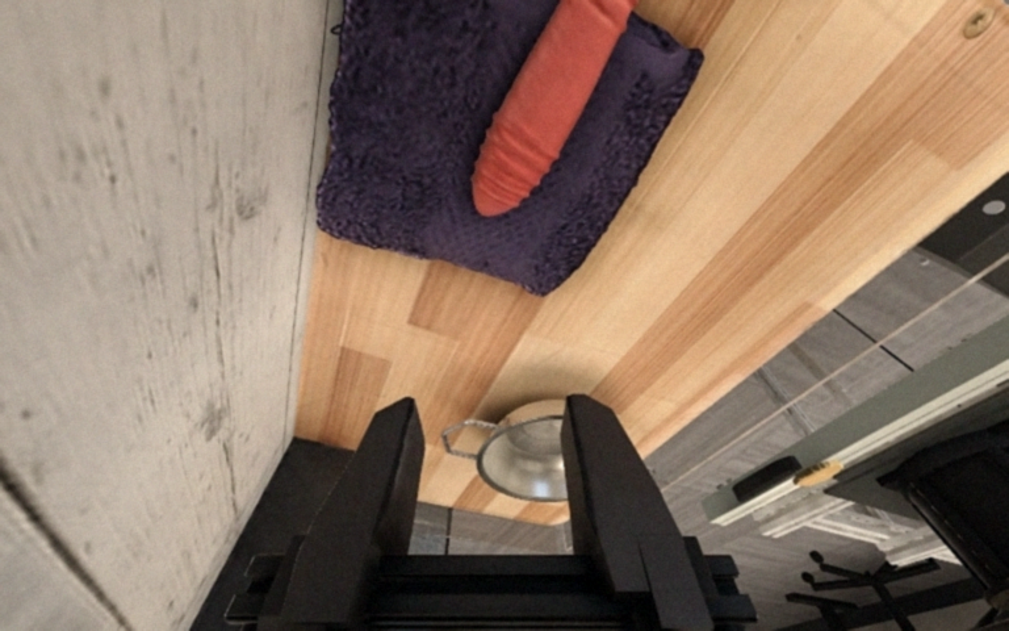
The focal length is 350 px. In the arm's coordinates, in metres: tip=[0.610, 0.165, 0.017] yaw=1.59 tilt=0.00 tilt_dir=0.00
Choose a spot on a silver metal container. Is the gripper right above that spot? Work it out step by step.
Silver metal container: at (514, 458)
Where the gripper would land: (499, 278)
Error right in the picture ≈ 0.010 m
Error up in the picture ≈ -0.143 m
Picture right, in the arm's axes = (cos(yaw), sin(yaw)) = (cos(1.59), sin(1.59)) = (-0.019, 1.000)
Picture up, in the arm's axes = (-sin(yaw), cos(yaw)) = (-1.000, -0.019)
Move = error right × picture right + error up × picture up = 0.010 × (-0.019, 1.000) + (-0.143) × (-1.000, -0.019) = (0.143, 0.013) m
Goal = tip + move = (0.610, 0.165) + (0.143, 0.013) = (0.753, 0.178) m
Distance to move = √(0.143² + 0.013²) = 0.144 m
Lined up (within 0.02 m)? 0.144 ≥ 0.02, so no
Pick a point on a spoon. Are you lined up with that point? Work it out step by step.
Spoon: at (541, 116)
Where the gripper would land: (499, 278)
Error right in the picture ≈ 0.014 m
Error up in the picture ≈ 0.073 m
Picture right, in the arm's axes = (cos(yaw), sin(yaw)) = (cos(1.59), sin(1.59)) = (-0.019, 1.000)
Picture up, in the arm's axes = (-sin(yaw), cos(yaw)) = (-1.000, -0.019)
Move = error right × picture right + error up × picture up = 0.014 × (-0.019, 1.000) + 0.073 × (-1.000, -0.019) = (-0.073, 0.013) m
Goal = tip + move = (0.610, 0.165) + (-0.073, 0.013) = (0.537, 0.178) m
Distance to move = √((-0.073)² + 0.013²) = 0.074 m
Lined up (within 0.02 m)? 0.074 ≥ 0.02, so no
